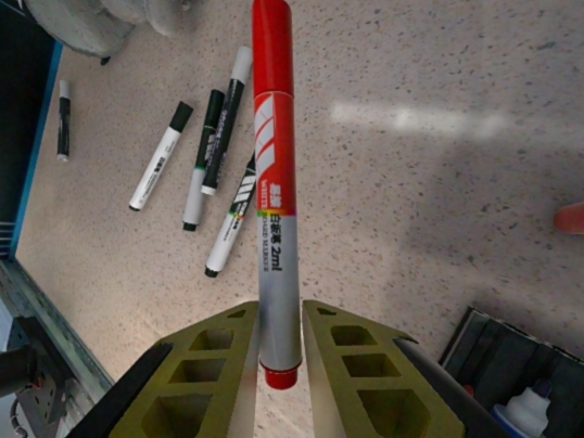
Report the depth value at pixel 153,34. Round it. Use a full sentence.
The depth of pixel 153,34 is 31 centimetres.
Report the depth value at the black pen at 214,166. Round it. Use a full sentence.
The depth of the black pen at 214,166 is 22 centimetres.
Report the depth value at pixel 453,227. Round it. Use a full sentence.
The depth of pixel 453,227 is 15 centimetres.
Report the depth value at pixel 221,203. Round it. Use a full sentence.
The depth of pixel 221,203 is 23 centimetres.
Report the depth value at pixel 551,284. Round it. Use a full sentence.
The depth of pixel 551,284 is 13 centimetres.
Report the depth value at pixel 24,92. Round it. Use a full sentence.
The depth of pixel 24,92 is 46 centimetres.
